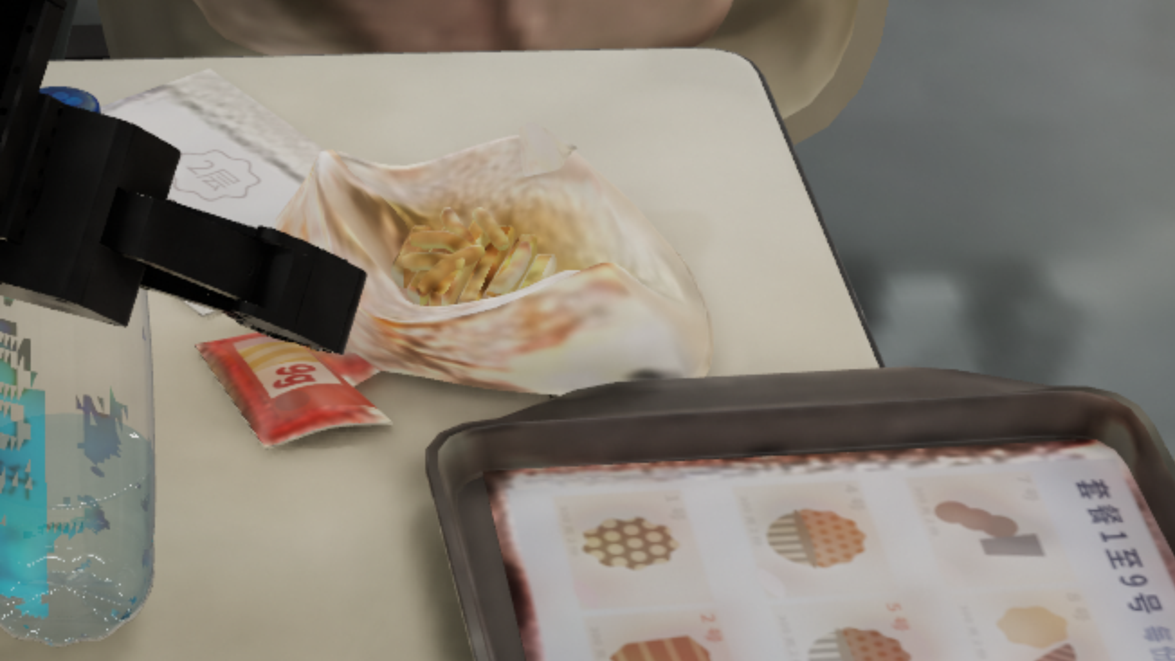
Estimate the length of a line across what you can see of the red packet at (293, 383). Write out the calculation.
True size ≈ 6.1 cm
Edges: (229, 397), (376, 367)
Size in the image = sqrt((376 - 229)^2 + (397 - 367)^2) = 150 px
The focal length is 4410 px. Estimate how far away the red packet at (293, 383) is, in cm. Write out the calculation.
Depth = focal length * true size / size in the image = 4410 * 6.1 / 150 = 179.3 cm
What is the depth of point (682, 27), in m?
2.714
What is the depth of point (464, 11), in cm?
265.4
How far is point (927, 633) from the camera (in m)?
1.639
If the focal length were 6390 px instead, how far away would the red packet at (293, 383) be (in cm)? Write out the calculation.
Depth = focal length * true size / size in the image = 6390 * 6.1 / 150 = 259.9 cm
